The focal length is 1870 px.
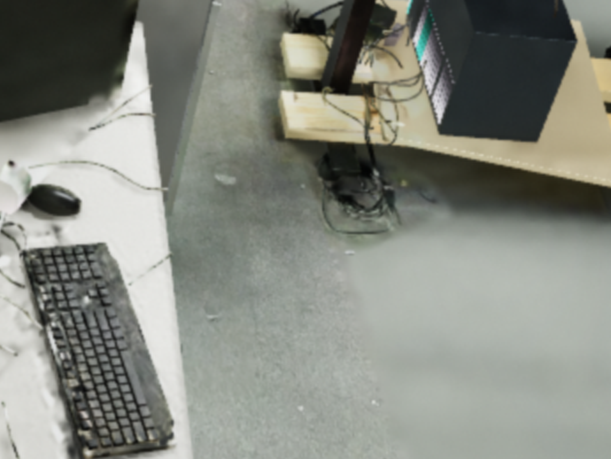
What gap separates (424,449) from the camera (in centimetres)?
409.9

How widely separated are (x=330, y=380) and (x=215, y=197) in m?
0.604

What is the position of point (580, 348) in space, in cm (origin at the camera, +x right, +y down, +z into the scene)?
(64.1, 27.7, 443.0)

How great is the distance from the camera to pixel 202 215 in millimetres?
4477

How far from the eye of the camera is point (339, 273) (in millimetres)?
4434

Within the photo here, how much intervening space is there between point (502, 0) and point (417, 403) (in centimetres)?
104.5

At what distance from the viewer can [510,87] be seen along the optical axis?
15.106 ft

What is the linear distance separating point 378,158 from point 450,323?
565 mm

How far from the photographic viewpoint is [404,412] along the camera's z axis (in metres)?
4.165

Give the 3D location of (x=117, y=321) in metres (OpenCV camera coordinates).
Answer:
(-0.321, 0.158, 3.196)

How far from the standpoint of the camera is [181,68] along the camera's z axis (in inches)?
157.08

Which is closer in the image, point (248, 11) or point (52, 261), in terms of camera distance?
point (52, 261)

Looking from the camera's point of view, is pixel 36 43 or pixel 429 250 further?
pixel 429 250

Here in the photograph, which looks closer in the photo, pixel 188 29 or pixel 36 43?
pixel 36 43

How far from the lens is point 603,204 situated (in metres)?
4.826

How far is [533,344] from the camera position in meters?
4.406

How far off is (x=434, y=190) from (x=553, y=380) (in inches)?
25.07
